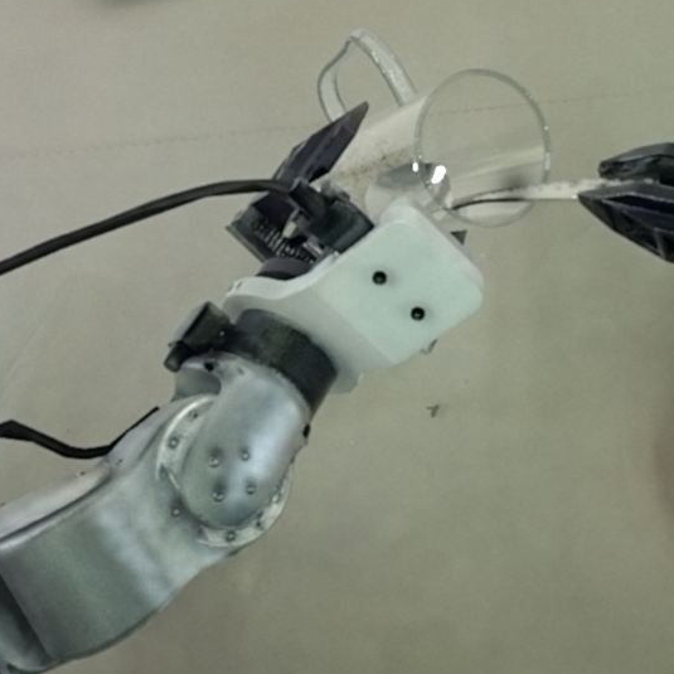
When point [125, 514] and point [450, 1] are compared by camera distance, the farther is point [450, 1].
A straight line from point [72, 416] to point [101, 66] would be 31.0 cm long.
From the lens, point [480, 310] is about 48.6 cm away.
The depth of point [548, 323] is 47.3 cm.
Between point [72, 416] and point [101, 66], the one lying at greater depth is point [101, 66].
The vector from point [480, 310] to point [125, 514] has a length of 26.2 cm.
